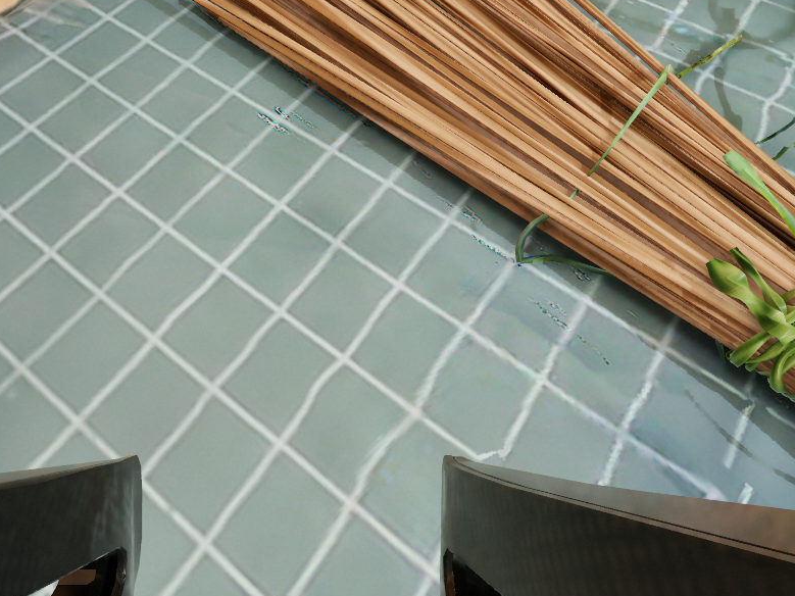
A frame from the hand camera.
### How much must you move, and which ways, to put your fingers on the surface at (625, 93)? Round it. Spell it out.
Right eighteen centimetres, up ten centimetres, forward twenty-four centimetres

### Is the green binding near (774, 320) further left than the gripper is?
No

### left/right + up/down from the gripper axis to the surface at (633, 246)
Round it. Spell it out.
Right fifteen centimetres, up two centimetres

